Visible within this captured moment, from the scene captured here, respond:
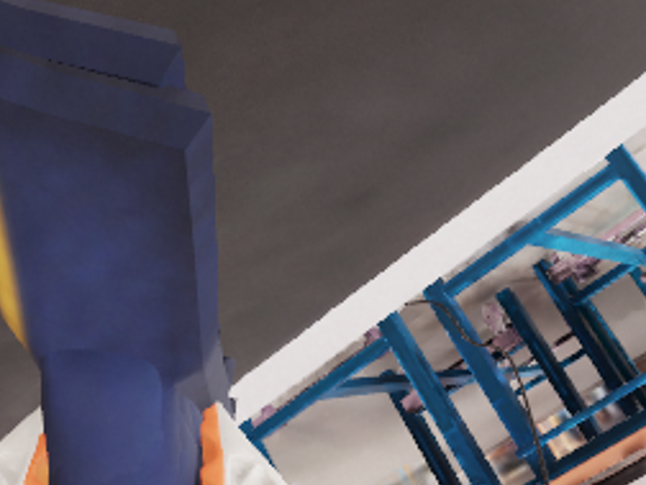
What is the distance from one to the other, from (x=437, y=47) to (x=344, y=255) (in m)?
0.23

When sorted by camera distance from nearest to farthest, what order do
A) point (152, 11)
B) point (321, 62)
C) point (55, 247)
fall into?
point (55, 247) < point (152, 11) < point (321, 62)

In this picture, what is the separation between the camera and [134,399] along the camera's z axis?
7.9 centimetres

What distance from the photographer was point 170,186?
66mm

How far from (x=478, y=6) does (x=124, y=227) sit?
1.498 feet

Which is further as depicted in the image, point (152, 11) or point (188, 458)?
point (152, 11)

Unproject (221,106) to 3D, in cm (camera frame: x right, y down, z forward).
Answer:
(-4.7, -6.2, 46.0)

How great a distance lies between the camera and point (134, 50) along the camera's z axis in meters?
0.06

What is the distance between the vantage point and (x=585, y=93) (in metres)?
0.68

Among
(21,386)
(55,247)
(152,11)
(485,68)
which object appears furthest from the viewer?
(21,386)

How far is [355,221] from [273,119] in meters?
0.19

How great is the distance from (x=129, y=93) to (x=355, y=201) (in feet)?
1.90

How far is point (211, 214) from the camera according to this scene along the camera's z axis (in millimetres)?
70

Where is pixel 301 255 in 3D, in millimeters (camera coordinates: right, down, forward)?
(-15, 9, 674)

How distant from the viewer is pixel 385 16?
1.531 feet

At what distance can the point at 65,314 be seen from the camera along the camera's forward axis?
0.251 feet

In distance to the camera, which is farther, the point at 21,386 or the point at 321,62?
the point at 21,386

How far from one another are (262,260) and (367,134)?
12.6 cm

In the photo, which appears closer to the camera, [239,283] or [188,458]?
[188,458]

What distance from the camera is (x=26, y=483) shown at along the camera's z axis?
0.293 feet

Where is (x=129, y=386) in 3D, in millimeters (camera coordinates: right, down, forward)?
(-15, 11, 79)

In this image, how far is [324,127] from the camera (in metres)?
0.53
